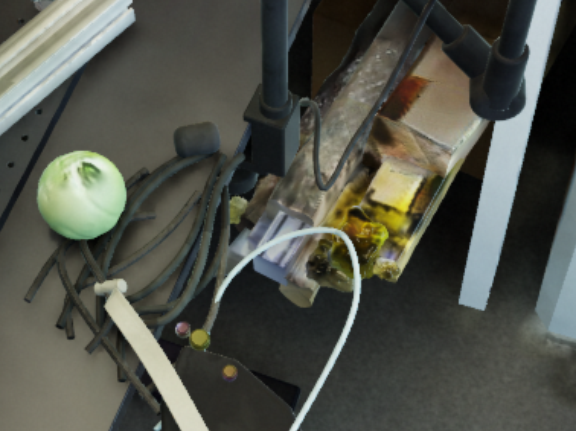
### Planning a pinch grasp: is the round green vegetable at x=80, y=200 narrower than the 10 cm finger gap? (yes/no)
yes

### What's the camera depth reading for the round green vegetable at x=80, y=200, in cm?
approximately 99.6 cm

